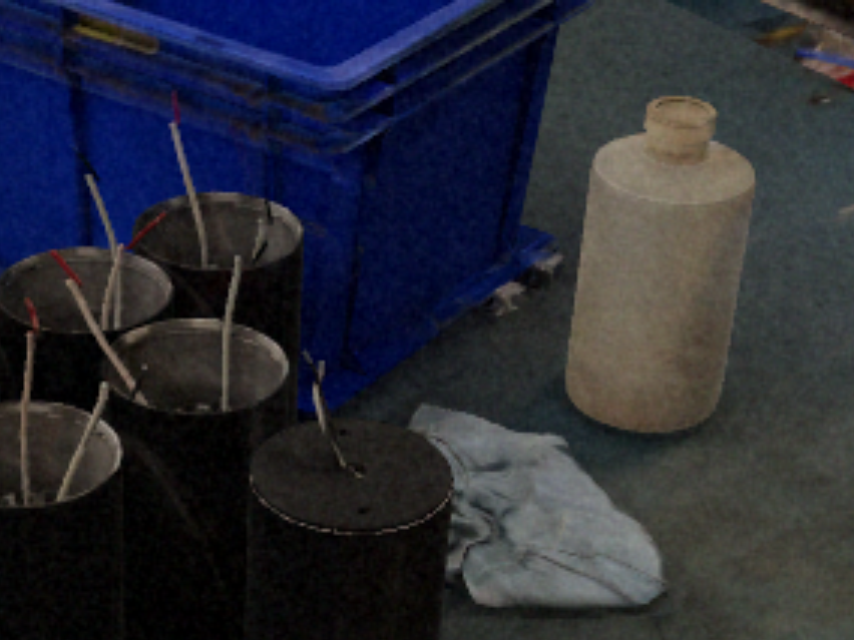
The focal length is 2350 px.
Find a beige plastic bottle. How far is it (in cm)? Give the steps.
Location: (648, 220)
Edge pixels: (639, 432), (677, 144)
Apparent size = sqrt((677 - 639)^2 + (432 - 144)^2) = 290 px
True size ≈ 17.8 cm
Depth = focal length * true size / apparent size = 2350 * 17.8 / 290 = 144.2 cm
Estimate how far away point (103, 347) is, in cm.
117.2
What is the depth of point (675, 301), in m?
1.382
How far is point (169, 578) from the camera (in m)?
1.205
